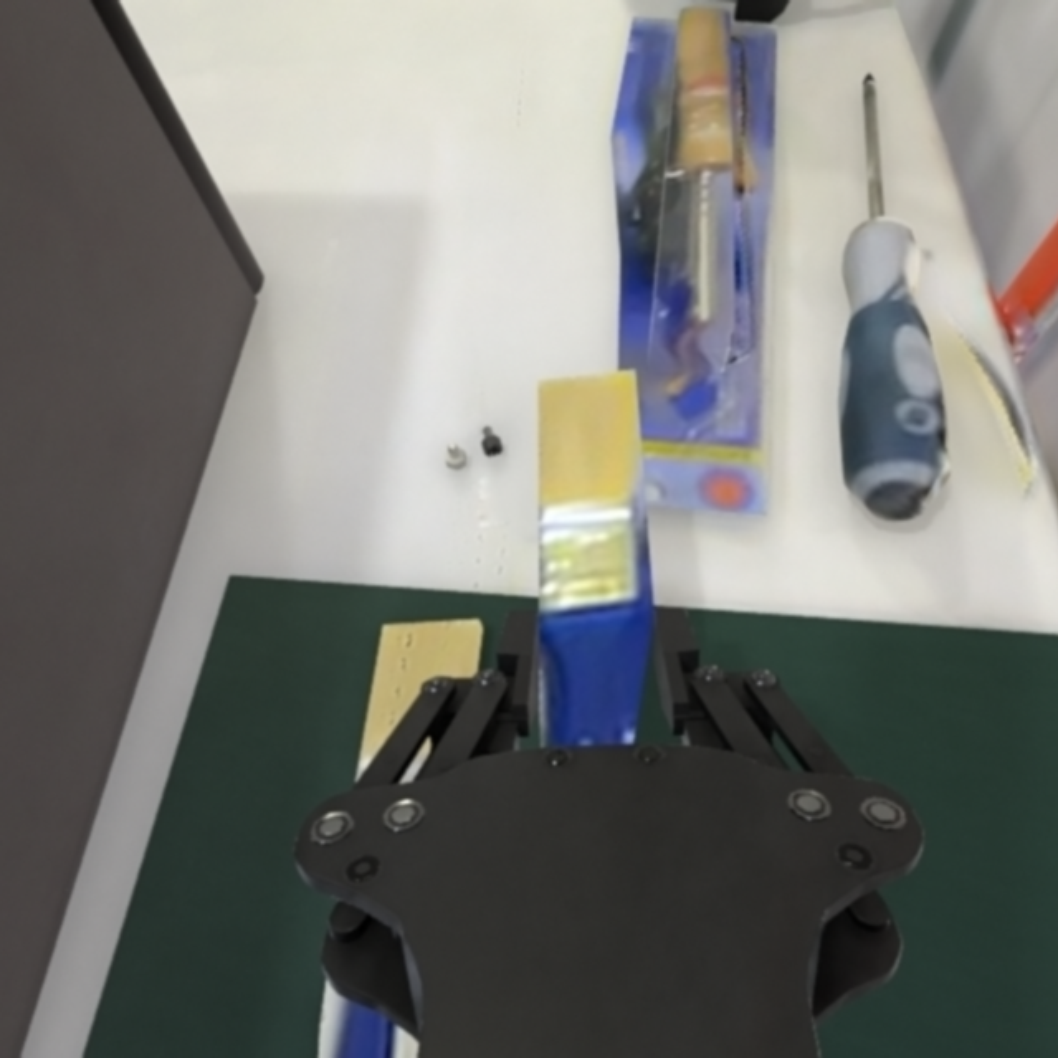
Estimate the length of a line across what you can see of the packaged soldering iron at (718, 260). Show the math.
Physical size ~ 6.2 cm
Endpoints: (620, 259), (771, 262)
Apparent size = sqrt((771 - 620)**2 + (262 - 259)**2) = 151 px
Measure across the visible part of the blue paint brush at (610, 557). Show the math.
Physical size ~ 2.8 cm
Endpoints: (539, 558), (649, 557)
Apparent size = sqrt((649 - 539)**2 + (558 - 557)**2) = 110 px
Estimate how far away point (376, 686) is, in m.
0.209
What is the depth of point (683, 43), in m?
0.333
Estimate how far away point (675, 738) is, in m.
0.211
